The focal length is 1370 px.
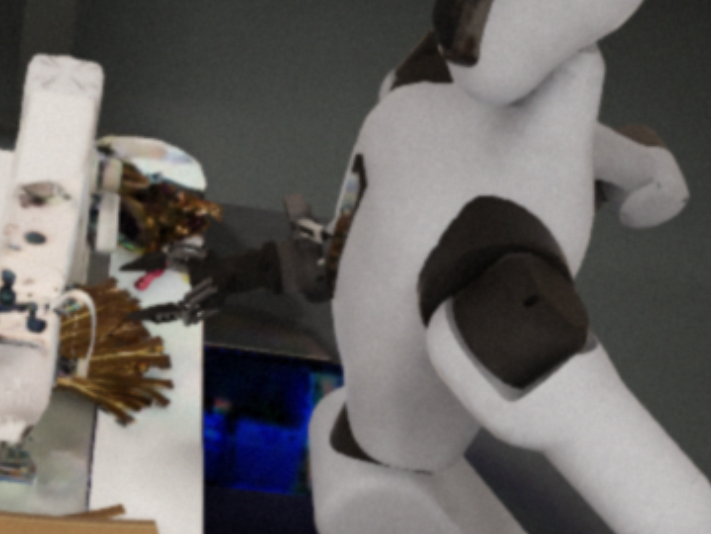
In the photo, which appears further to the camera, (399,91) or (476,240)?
(399,91)

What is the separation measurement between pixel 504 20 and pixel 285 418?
53.02 inches

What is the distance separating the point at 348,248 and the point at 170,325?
21.43 inches

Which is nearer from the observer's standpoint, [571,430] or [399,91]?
[571,430]

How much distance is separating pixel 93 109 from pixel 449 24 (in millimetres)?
680

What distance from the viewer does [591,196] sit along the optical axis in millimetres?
1267

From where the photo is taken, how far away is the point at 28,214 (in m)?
1.52

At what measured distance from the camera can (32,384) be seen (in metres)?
1.39

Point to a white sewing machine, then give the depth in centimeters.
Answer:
[48,196], 155.5 centimeters

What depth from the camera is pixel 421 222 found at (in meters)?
1.23

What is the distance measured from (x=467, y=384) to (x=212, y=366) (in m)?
1.22

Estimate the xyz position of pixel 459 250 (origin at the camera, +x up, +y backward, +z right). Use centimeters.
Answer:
(1.4, -118.5, 8.8)

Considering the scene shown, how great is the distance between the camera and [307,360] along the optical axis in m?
2.35

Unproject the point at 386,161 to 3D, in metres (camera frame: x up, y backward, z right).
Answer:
(0.100, -1.300, 0.028)

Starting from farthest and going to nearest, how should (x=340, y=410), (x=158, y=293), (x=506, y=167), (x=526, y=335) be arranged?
(x=158, y=293) > (x=340, y=410) > (x=506, y=167) > (x=526, y=335)

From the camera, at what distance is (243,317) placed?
2.39 metres

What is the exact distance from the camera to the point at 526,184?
124.1 centimetres

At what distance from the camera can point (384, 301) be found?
126.6 cm
